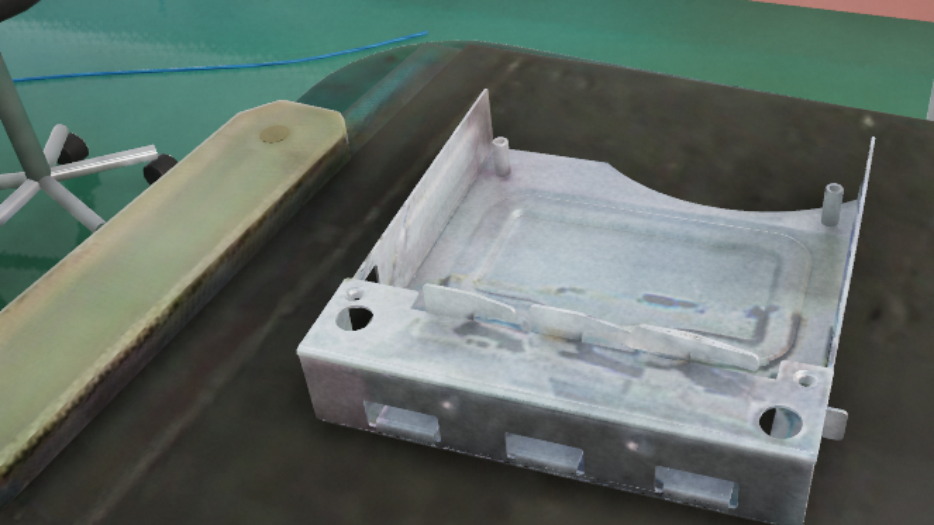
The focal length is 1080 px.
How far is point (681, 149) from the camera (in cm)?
32.2
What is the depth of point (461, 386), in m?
0.222
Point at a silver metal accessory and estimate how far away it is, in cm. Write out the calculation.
Pixel: (627, 297)
Edges: (384, 231), (839, 334)
Apparent size = sqrt((839 - 384)**2 + (334 - 231)**2) = 467 px
Actual size ~ 11.3 cm
Depth = focal length * actual size / apparent size = 1080 * 11.3 / 467 = 26.1 cm
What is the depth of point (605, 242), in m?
0.288
